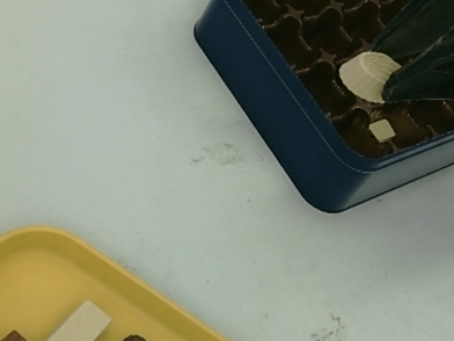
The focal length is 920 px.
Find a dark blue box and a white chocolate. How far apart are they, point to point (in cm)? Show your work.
Dark blue box: at (284, 131), depth ≈ 63.2 cm
White chocolate: at (365, 75), depth ≈ 51.0 cm
Difference across the image ≈ 6.5 cm
Depth difference = 63.2 − 51.0 = 12.2 cm
Distance = √(difference across the image² + depth difference²) = √(6.5² + 12.2²) = 13.8 cm
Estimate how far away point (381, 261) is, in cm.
62.6
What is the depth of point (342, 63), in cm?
67.9
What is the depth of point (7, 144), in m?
0.549
